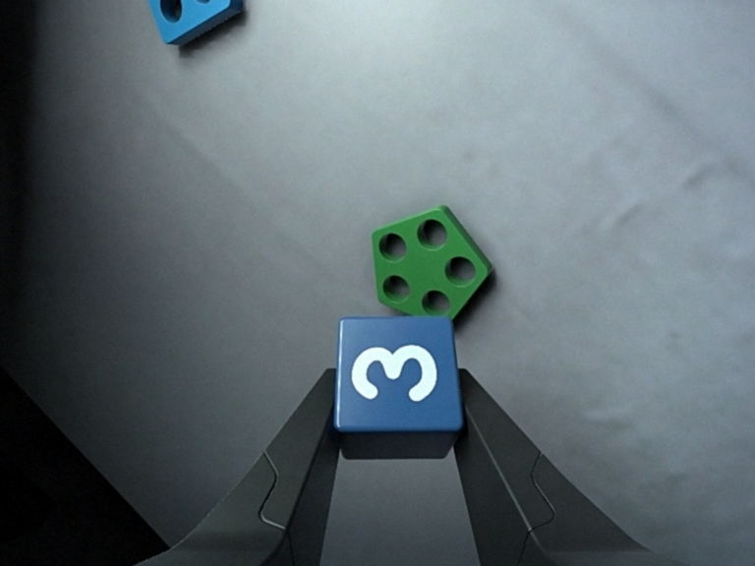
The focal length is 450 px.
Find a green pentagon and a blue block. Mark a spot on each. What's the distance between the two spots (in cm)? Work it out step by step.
Green pentagon: pixel (421, 254), depth: about 18.9 cm
Blue block: pixel (415, 403), depth: about 10.1 cm
Gap across the image: about 4.0 cm
Depth gap = 18.9 - 10.1 = 8.8 cm
Straight-line distance = sqrt(gap across the image^2 + depth gap^2) = sqrt(4.0^2 + 8.8^2) = 9.7 cm
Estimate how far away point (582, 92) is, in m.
0.153
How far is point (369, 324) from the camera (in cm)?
11.2
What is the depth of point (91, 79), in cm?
24.4
